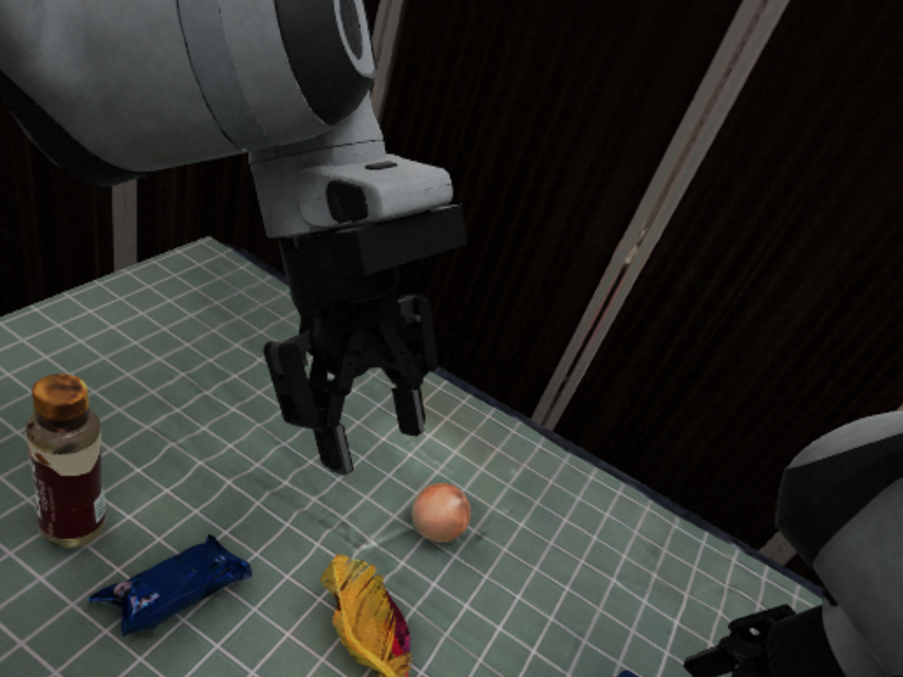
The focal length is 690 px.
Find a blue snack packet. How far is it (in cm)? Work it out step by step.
Pixel: (188, 586)
Opposite edges: (159, 563), (183, 610)
Apparent size = √((183 - 159)² + (610 - 563)²) = 53 px
True size ≈ 4.6 cm
Distance = focal length × true size / apparent size = 690 × 4.6 / 53 = 59.9 cm
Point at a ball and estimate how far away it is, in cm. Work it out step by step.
Pixel: (436, 518)
Opposite edges: (441, 482), (441, 541)
Apparent size = 541 - 482 = 59 px
True size ≈ 6.2 cm
Distance = focal length × true size / apparent size = 690 × 6.2 / 59 = 72.5 cm
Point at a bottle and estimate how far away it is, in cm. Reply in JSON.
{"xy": [81, 497], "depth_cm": 59.7}
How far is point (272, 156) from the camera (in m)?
0.419
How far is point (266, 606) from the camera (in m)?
0.644
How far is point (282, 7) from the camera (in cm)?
30.6
